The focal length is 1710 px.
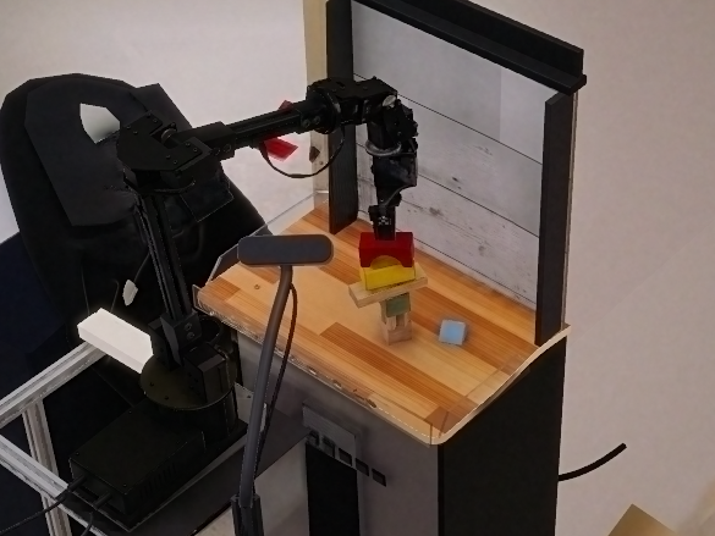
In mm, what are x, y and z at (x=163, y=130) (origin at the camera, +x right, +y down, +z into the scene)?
(-191, -136, 1679)

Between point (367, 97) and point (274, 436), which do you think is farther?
point (274, 436)

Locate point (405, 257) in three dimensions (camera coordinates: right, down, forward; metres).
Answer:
(0.055, -0.013, 1.955)

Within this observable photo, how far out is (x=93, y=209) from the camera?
2.253 meters

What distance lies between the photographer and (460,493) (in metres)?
2.043

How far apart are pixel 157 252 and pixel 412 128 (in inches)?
12.61

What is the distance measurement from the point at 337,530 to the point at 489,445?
0.275 meters

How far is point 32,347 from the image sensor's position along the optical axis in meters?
2.154

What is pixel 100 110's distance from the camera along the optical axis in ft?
8.103

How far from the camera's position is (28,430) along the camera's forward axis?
207.4 cm

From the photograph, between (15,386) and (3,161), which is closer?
(15,386)

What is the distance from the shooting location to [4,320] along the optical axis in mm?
2194

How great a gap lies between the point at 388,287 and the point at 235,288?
0.247 m

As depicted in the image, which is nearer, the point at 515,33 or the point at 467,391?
the point at 515,33

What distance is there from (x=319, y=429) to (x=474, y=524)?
225mm

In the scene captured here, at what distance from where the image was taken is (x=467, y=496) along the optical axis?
2.061 meters

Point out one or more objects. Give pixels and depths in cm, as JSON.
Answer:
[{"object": "wooden plank block", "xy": [359, 299], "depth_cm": 197.8}, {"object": "red arch", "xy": [401, 242], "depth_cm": 195.4}]

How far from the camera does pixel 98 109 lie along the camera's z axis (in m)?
2.474
